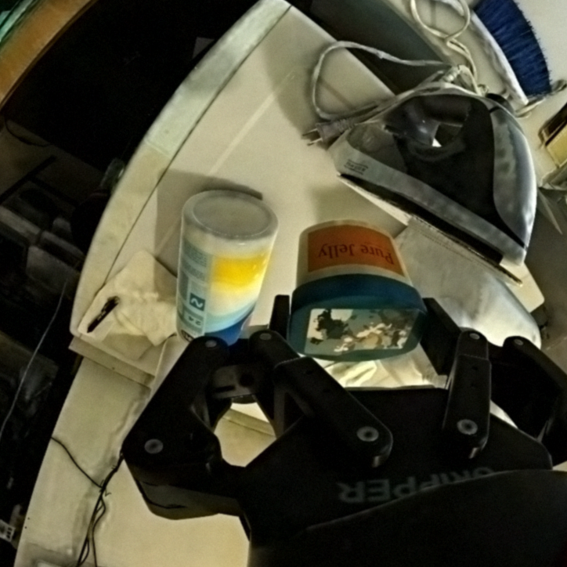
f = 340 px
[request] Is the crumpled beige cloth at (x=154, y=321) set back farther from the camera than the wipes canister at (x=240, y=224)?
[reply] Yes
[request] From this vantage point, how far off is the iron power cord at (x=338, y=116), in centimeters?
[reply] 33.4 cm
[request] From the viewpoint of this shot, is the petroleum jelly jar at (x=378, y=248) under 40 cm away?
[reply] Yes
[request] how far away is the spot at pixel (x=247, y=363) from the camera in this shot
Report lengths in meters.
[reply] 0.114 m
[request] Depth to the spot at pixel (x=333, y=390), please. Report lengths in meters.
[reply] 0.085 m
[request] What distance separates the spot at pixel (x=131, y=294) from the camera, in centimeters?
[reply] 51.4 cm
